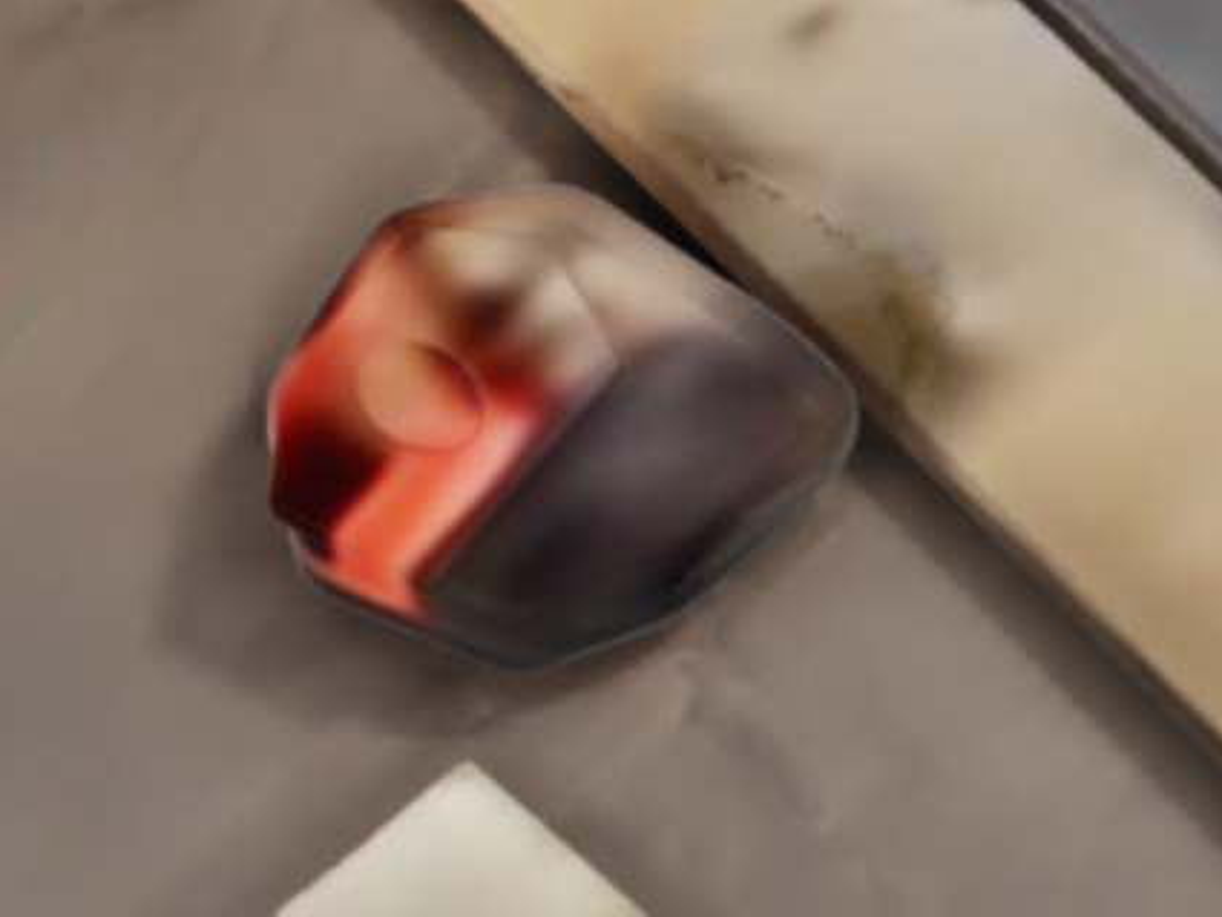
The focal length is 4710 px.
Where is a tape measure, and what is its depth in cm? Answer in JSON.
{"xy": [567, 490], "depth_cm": 79.0}
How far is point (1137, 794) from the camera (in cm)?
80.2
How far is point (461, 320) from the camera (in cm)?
80.4
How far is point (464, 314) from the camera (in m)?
0.804
